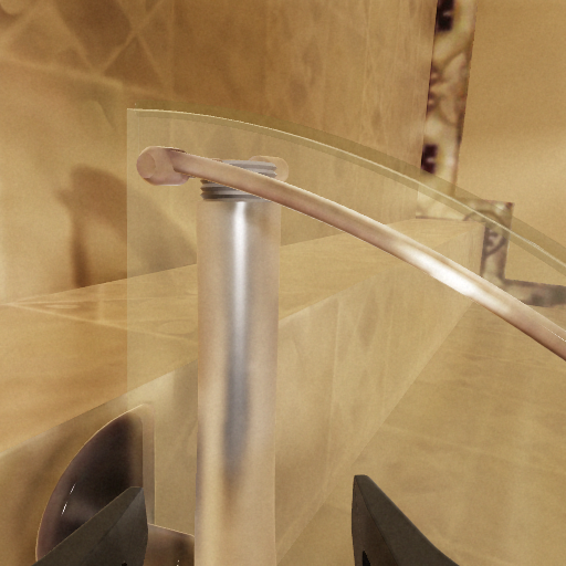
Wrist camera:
Question: What's the camera's distance to point (49, 565) (millimeters)? Answer in JSON.
Answer: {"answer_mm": 79}

Question: how far away is point (153, 171) from the camera in this shot
Give it in millimeters. Answer in JSON.
Answer: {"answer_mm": 105}

Question: depth of point (402, 152)
Give it in millimeters. Answer in JSON.
Answer: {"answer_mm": 1033}

Question: Point (90, 460) vs point (115, 123): is the first one nearer the camera? Answer in JSON.
Answer: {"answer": true}

